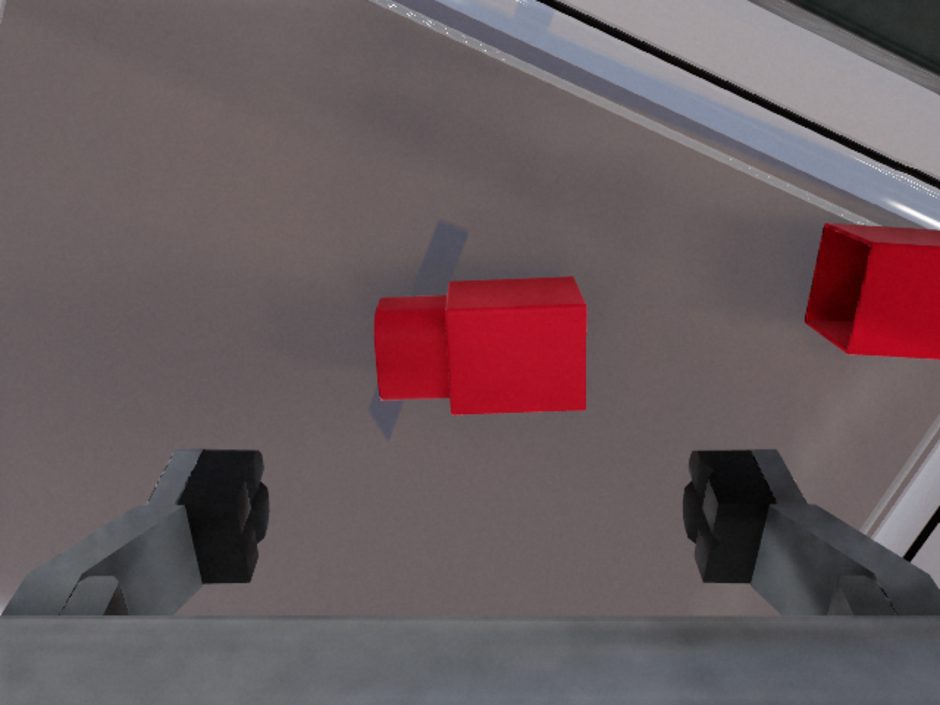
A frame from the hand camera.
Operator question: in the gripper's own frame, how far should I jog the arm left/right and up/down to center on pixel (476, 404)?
1 mm right / 31 mm down.
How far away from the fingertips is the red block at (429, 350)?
77 mm.
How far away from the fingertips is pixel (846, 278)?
154 mm.
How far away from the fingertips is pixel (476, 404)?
76 mm.
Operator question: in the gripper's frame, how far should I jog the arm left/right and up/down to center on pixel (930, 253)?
119 mm right / 11 mm up.
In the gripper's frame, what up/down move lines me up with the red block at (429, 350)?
16 mm down.
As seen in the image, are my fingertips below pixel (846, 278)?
Yes.
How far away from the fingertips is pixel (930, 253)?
143 mm.
